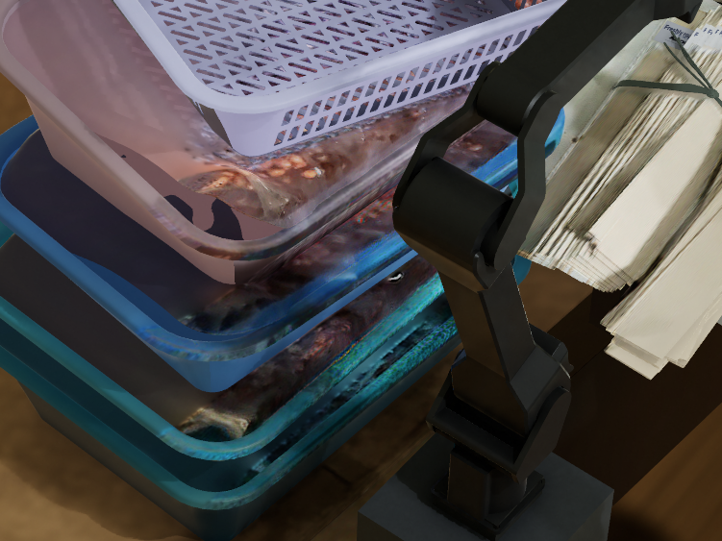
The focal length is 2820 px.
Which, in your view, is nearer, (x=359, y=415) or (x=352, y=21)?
(x=352, y=21)

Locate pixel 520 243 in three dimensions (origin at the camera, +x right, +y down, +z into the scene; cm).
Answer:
(10.4, -1.8, 184.2)

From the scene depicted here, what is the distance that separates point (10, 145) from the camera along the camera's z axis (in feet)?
7.407

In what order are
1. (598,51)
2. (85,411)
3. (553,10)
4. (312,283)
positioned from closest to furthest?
(598,51)
(553,10)
(312,283)
(85,411)

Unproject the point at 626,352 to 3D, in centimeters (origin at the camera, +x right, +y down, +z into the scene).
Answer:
(21.1, 6.5, 224.7)

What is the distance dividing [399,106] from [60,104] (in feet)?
0.828

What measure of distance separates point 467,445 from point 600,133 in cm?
43.9

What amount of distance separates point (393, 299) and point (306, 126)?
0.283 meters

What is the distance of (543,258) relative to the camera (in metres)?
2.308

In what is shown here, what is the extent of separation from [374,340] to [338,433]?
0.168 meters

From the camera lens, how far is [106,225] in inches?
85.82

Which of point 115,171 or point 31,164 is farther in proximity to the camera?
point 31,164

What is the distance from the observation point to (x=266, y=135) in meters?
2.012

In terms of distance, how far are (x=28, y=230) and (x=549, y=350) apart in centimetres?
43.0

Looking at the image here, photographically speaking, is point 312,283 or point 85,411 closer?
point 312,283

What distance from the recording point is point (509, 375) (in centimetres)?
200.6

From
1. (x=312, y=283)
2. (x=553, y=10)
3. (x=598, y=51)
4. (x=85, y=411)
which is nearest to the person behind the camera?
(x=598, y=51)

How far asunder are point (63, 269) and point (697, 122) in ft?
1.896

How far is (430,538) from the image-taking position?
212.9cm

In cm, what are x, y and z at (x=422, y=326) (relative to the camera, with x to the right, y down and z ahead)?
(5.2, 4.8, 240.7)

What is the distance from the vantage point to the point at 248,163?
2.079 m

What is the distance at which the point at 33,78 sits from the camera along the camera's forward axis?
210.6 centimetres

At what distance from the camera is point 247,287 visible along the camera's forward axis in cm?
212.4
